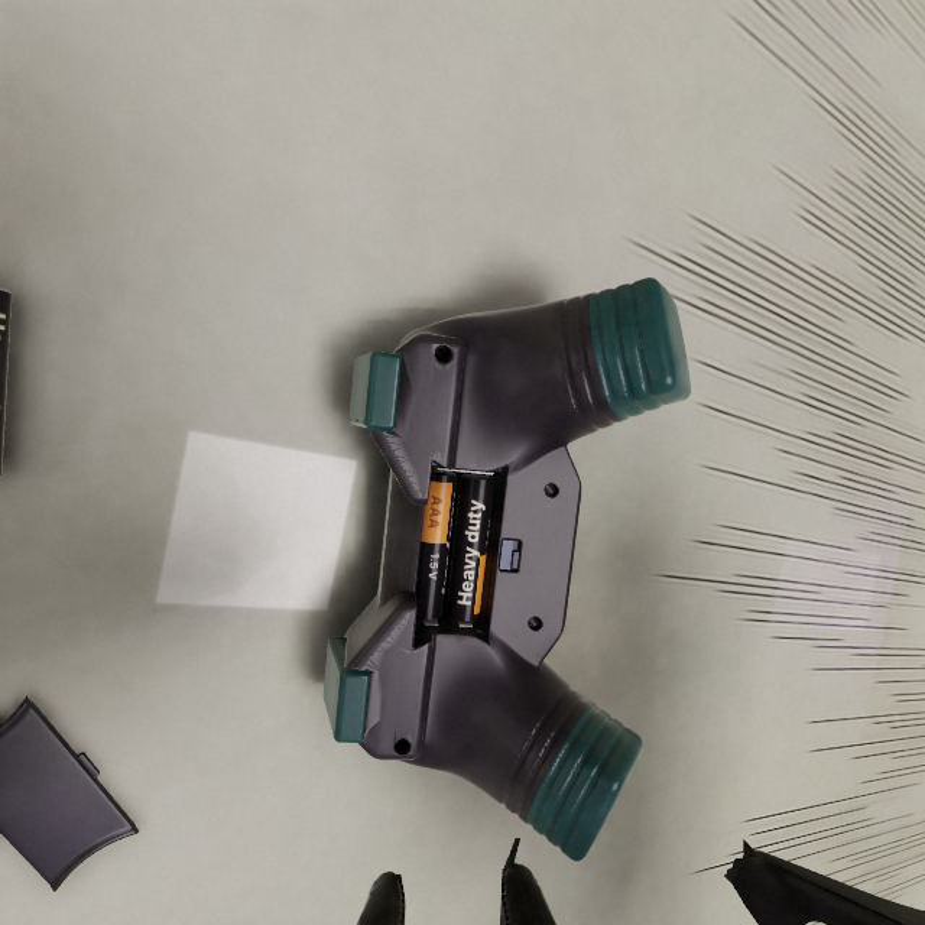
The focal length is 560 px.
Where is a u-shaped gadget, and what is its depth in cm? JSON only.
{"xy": [448, 706], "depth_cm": 16.0}
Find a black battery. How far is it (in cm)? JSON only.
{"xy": [435, 539], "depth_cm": 16.0}
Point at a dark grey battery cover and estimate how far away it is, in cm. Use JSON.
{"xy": [77, 820], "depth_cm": 14.8}
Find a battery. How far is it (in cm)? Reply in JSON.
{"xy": [466, 523], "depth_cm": 16.2}
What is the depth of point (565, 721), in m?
0.15
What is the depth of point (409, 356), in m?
0.14
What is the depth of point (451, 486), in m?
0.16
